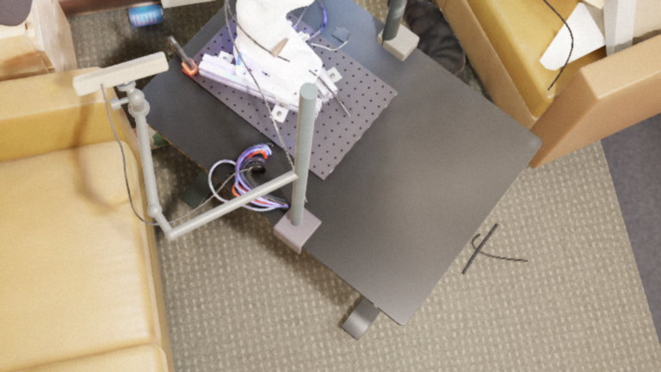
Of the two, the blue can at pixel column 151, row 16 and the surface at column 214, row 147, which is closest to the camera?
The surface at column 214, row 147.
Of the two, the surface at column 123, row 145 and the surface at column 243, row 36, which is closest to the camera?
The surface at column 243, row 36.
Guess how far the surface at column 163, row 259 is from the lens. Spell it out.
Two hundred sixty-two centimetres.
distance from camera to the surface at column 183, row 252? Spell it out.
Two hundred sixty-three centimetres.
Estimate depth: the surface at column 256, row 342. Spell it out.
Two hundred fifty-six centimetres.
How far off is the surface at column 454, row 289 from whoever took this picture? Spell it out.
Two hundred sixty-six centimetres.
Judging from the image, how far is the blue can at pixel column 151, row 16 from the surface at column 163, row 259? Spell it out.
Eighty-seven centimetres.
